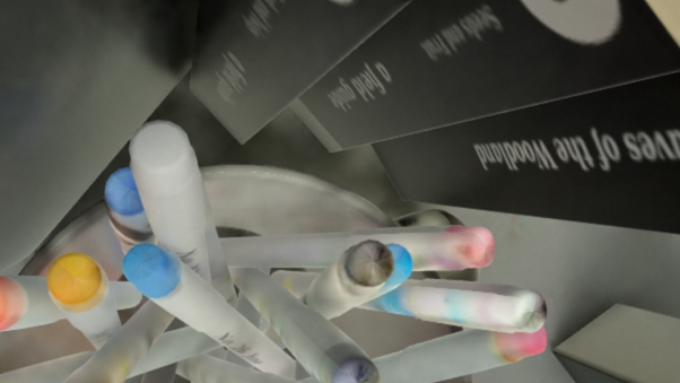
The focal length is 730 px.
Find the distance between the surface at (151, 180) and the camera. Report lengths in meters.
0.099 meters
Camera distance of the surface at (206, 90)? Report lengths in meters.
0.223 meters
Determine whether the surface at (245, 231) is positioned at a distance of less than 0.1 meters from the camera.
nope
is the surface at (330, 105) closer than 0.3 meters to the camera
yep
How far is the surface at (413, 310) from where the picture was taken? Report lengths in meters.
0.162 meters
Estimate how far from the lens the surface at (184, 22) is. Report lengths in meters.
0.162 meters
